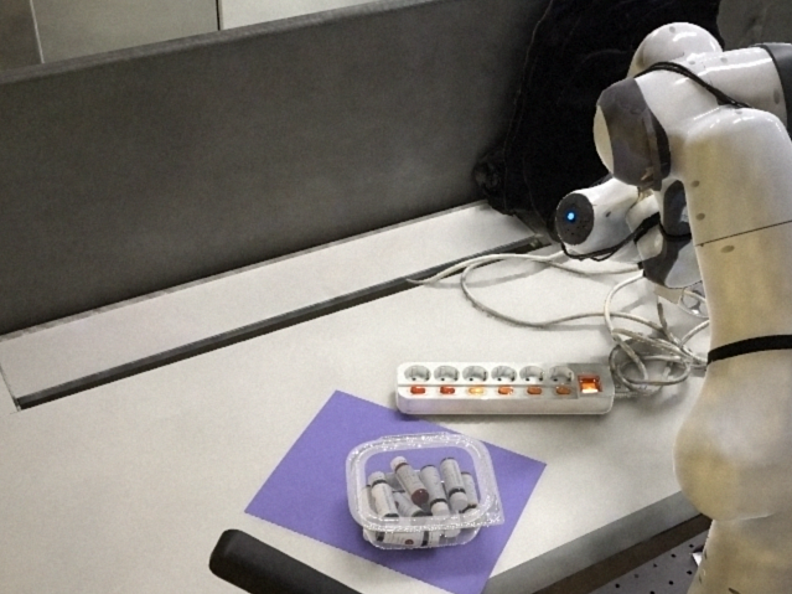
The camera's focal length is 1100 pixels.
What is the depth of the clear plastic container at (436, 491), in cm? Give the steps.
Real size ≈ 19.0 cm
Opposite edges: (348, 497), (496, 483)
Apparent size = √((496 - 348)² + (497 - 483)²) = 149 px
Depth = focal length × real size / apparent size = 1100 × 19.0 / 149 = 140.3 cm
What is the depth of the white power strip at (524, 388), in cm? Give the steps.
Real size ≈ 34.3 cm
Opposite edges: (395, 388), (624, 388)
Apparent size = 624 - 395 = 229 px
Depth = focal length × real size / apparent size = 1100 × 34.3 / 229 = 164.8 cm
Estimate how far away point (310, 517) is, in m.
1.428
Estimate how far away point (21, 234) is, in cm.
158.9
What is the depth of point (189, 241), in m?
1.749
